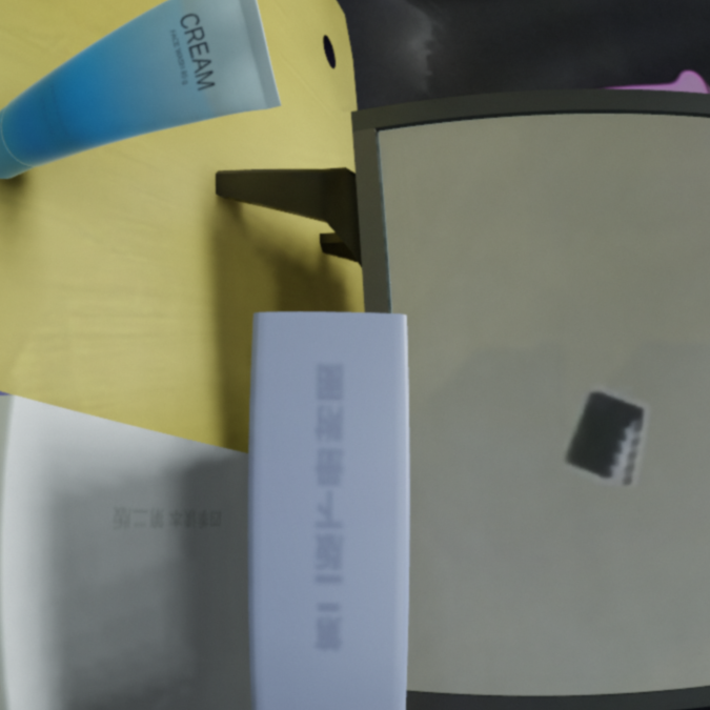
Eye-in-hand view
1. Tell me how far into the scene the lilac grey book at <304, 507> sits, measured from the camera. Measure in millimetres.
approx. 96mm
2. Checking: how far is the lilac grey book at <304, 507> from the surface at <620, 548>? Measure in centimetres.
approx. 25.3cm
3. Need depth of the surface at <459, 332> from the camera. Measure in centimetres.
approx. 29.4cm
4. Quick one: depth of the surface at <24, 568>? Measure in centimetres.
approx. 11.7cm
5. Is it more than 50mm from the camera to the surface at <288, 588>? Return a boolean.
true
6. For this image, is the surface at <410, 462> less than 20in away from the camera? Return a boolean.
true
